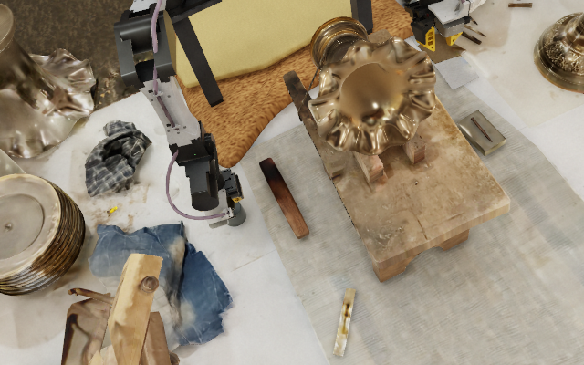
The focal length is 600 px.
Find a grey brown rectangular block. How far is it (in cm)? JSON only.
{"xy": [496, 136], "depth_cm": 146.9}
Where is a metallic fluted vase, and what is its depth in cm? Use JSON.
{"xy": [374, 99], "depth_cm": 116.9}
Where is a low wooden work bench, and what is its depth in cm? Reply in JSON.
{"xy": [443, 190], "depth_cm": 113.3}
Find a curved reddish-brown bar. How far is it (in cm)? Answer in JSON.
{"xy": [288, 202], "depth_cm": 146.8}
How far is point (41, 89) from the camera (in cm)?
172.2
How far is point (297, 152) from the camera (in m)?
1.576
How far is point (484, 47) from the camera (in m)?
1.647
